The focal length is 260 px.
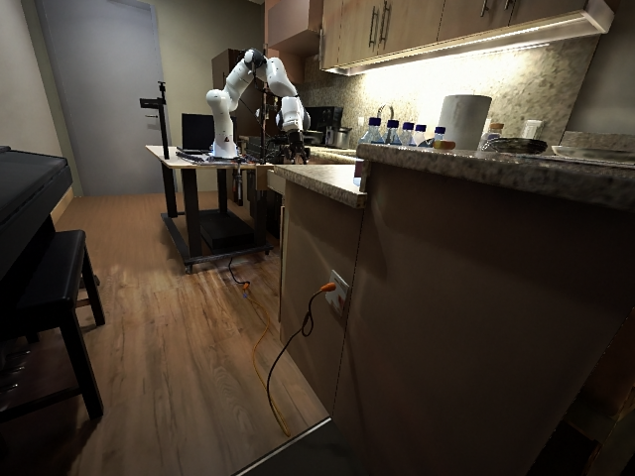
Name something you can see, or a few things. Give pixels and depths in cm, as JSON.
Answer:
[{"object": "piano bench", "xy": [44, 269], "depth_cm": 86.1}]

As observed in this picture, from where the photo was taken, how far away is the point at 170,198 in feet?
8.112

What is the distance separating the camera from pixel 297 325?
1123mm

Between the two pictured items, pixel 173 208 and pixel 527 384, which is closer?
pixel 527 384

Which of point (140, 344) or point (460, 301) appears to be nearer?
point (460, 301)

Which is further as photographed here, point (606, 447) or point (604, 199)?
point (606, 447)

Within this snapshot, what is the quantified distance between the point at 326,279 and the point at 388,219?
1.125ft

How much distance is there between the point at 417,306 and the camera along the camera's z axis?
0.580 metres

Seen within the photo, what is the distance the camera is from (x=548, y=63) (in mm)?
1190

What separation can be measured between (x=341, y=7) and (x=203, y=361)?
2.311 m

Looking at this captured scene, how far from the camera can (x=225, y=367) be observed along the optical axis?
45.28 inches

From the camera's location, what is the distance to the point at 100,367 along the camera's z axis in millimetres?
1098

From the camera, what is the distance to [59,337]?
4.006 ft

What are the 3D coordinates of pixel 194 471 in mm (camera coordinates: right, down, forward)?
(-373, 712, 802)

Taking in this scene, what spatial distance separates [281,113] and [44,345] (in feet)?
4.997

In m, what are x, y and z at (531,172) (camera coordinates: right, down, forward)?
(0.289, -0.089, 0.355)

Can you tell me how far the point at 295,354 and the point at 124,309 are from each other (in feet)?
3.245

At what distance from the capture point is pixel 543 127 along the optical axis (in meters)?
1.235
